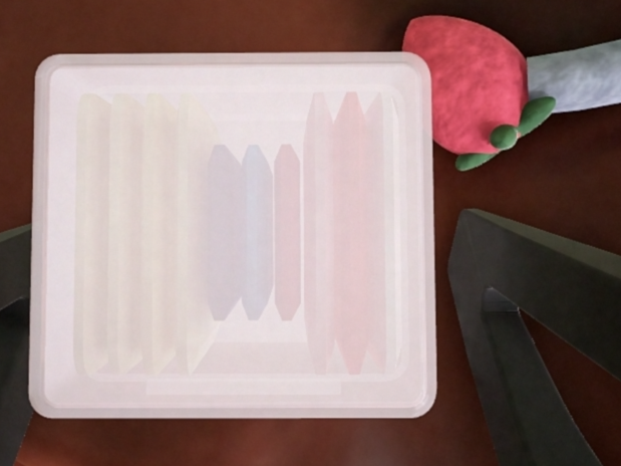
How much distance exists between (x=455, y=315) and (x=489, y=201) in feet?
0.081

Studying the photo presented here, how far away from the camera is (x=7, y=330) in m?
0.073

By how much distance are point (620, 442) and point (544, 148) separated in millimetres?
57

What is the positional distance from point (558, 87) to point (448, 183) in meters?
0.027

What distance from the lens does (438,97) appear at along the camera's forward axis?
0.084 metres

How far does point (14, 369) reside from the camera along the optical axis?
7.0 centimetres

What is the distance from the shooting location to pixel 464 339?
0.269 ft

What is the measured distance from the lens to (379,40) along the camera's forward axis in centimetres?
9.7

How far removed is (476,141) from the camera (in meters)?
0.085

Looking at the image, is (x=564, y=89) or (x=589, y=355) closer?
(x=589, y=355)

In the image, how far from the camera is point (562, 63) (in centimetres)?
8.0

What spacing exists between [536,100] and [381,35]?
35 mm

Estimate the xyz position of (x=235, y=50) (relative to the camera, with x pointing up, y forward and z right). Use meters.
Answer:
(0.039, 0.096, -0.016)

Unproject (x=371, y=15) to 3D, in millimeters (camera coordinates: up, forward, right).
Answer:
(47, 97, 13)

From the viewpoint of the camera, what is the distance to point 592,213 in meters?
0.092

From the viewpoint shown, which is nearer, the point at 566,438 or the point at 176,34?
the point at 566,438
